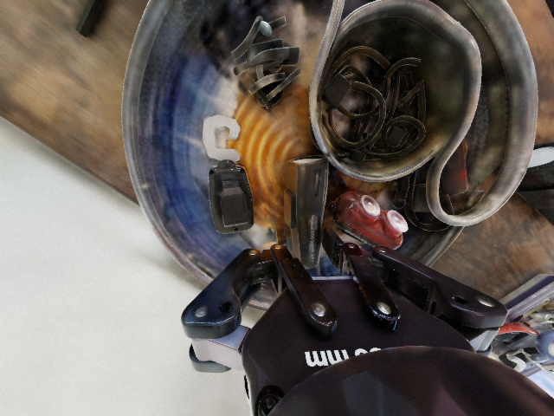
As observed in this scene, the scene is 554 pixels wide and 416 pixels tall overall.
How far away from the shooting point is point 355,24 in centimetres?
9.9

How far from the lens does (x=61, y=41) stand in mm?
135

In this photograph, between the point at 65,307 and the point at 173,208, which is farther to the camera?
the point at 173,208

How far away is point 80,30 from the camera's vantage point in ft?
0.422

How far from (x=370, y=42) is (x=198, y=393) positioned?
25.6cm

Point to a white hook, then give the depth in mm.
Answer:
(210,148), 145 mm

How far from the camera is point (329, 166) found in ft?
0.506

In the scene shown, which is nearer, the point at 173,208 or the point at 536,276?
the point at 173,208

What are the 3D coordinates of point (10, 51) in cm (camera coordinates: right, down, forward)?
(-21.8, -12.8, 13.8)

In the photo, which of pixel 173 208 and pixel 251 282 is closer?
pixel 251 282

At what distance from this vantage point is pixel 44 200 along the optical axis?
5.02 inches

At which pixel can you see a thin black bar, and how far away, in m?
(91, 7), 0.124 m

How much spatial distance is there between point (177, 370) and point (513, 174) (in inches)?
10.48

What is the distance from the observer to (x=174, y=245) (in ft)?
0.479

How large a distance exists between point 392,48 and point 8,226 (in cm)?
27.7

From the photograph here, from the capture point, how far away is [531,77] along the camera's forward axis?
10.4 cm

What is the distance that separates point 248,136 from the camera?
14.8 centimetres

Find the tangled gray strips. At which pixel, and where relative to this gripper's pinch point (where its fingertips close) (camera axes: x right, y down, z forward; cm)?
(256, 61), offset (-3.9, -12.1, -5.9)

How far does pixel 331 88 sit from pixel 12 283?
0.220m

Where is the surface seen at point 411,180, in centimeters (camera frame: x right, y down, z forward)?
(12.0, -2.4, 15.0)
